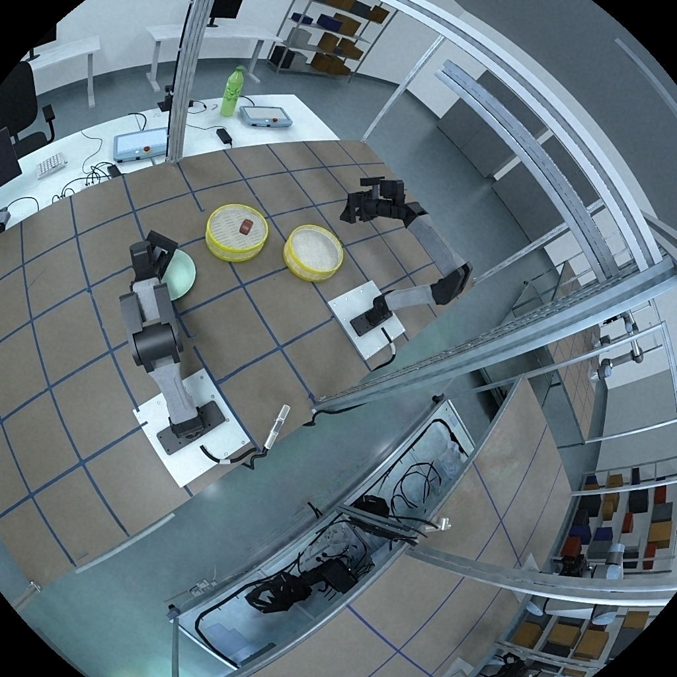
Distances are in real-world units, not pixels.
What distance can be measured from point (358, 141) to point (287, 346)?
1490 mm

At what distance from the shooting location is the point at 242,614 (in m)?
1.024

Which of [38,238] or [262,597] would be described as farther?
[262,597]

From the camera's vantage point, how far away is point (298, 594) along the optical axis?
1171 mm

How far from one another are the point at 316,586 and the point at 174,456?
1.305 m

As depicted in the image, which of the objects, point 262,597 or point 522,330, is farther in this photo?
point 262,597

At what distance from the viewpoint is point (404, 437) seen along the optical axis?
6.528 feet

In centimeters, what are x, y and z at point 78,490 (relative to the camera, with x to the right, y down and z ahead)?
(-72.0, 42.0, 49.6)

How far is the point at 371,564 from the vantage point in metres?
1.429

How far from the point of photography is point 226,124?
1.267 meters

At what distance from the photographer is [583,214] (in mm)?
210

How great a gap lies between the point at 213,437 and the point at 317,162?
4.438 ft

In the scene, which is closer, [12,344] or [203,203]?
[12,344]

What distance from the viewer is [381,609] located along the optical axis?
0.730 meters

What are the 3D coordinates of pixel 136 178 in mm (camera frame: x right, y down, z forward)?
(-818, -647, 856)

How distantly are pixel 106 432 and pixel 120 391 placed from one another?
126mm

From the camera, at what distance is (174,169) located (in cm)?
94.6
